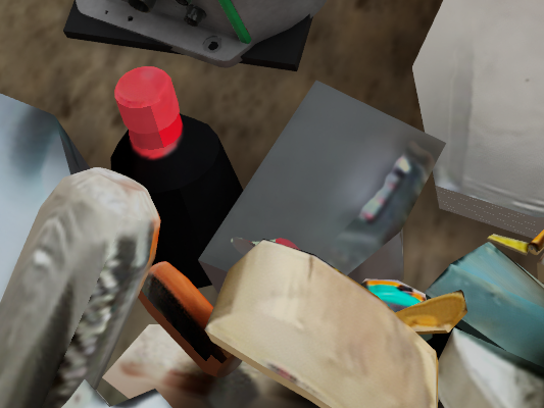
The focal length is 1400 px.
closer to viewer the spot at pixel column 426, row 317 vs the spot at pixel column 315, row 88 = spot at pixel column 426, row 317
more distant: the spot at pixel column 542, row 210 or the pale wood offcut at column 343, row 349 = spot at pixel column 542, row 210
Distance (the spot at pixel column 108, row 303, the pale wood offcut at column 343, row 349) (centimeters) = 14.6
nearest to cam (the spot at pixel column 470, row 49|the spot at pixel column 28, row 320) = spot at pixel column 28, row 320
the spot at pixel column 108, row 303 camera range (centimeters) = 84.9
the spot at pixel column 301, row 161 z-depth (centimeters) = 98.2
